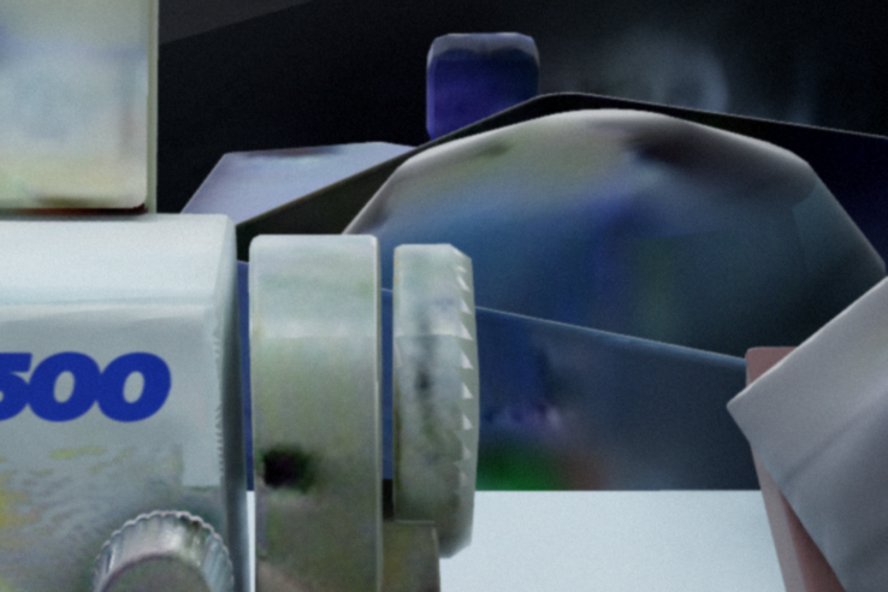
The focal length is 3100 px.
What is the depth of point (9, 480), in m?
0.863
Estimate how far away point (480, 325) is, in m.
1.371
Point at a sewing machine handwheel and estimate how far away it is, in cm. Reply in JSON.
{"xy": [449, 461], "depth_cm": 84.4}
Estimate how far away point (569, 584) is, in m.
1.173
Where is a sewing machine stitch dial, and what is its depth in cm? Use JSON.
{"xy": [188, 575], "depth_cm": 83.9}
